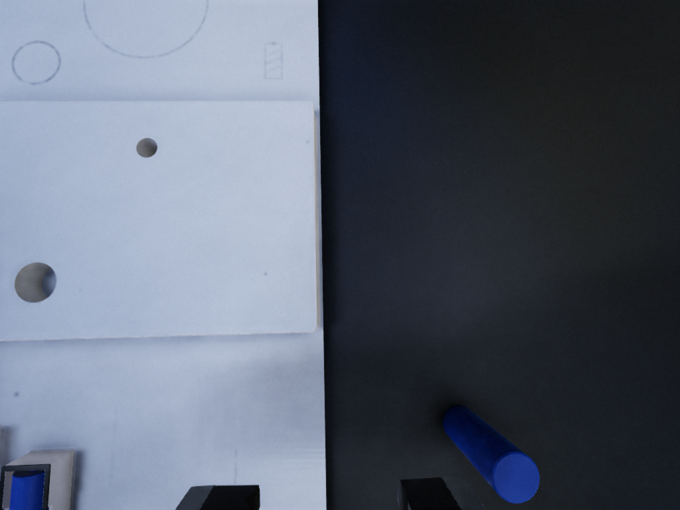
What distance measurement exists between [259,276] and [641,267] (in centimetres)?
19.3

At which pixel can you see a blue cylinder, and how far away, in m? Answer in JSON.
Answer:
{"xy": [523, 475], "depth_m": 0.112}

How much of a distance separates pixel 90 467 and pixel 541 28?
31.4 cm

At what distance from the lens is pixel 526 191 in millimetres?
176

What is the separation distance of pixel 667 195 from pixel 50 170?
0.30m

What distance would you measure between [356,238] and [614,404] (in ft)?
0.49

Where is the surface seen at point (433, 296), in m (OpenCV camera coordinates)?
(0.047, 0.021, 0.168)

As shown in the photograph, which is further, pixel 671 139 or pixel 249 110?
pixel 671 139

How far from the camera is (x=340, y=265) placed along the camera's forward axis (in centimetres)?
16.8

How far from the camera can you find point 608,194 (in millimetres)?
178

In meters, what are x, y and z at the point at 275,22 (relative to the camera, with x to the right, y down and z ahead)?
(-0.034, -0.121, 0.175)

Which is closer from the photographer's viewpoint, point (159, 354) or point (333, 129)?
point (159, 354)

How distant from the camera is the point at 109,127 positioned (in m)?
0.15

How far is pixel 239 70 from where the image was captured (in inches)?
6.73

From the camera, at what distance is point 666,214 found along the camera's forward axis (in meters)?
0.18

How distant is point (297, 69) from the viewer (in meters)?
0.17

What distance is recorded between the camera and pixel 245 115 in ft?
0.51
